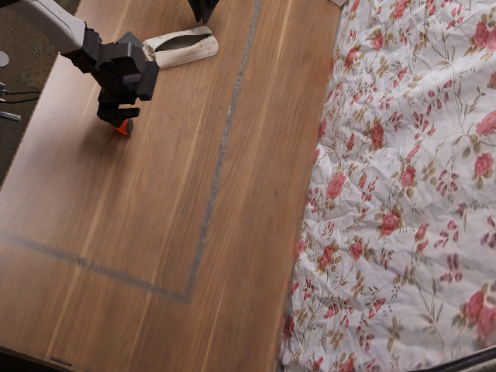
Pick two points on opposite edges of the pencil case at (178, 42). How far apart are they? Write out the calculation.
Real size ~ 8.8 cm
Edges: (176, 31), (184, 64)
Size in pixels = sqrt((184 - 176)**2 + (64 - 31)**2) = 34 px
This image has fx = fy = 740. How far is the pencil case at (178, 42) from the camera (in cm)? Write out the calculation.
Depth = focal length * real size / size in pixels = 740 * 8.8 / 34 = 191.5 cm
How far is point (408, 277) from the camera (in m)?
1.459
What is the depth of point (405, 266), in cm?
147.4
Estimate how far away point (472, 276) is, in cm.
129.8
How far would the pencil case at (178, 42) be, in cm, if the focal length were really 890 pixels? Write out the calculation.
Depth = focal length * real size / size in pixels = 890 * 8.8 / 34 = 230.4 cm
